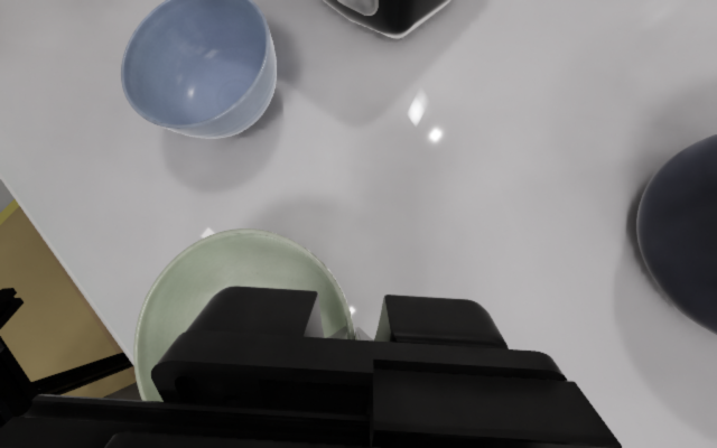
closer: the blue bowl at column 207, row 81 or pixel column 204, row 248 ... Pixel column 204, row 248
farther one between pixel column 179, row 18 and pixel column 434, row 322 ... Pixel column 179, row 18
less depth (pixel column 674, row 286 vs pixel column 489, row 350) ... Pixel column 489, row 350
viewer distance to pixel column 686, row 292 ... 16.4 centimetres
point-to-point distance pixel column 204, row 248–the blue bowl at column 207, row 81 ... 20.4 centimetres
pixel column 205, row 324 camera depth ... 4.0 centimetres
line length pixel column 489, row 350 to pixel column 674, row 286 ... 23.5 centimetres
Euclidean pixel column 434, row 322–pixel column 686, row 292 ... 23.7 centimetres
